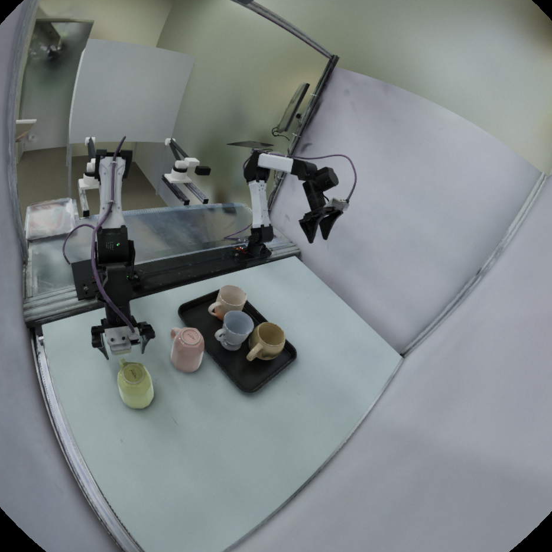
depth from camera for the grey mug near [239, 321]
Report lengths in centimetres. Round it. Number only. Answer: 73
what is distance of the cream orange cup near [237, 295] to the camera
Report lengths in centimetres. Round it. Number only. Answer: 81
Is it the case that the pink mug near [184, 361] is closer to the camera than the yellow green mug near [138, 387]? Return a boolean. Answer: false
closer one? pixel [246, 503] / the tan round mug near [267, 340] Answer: pixel [246, 503]
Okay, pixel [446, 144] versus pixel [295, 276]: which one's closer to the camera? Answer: pixel [446, 144]
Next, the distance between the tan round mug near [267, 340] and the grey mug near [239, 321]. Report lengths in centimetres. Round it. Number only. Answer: 12
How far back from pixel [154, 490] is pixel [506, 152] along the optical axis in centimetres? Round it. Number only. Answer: 20
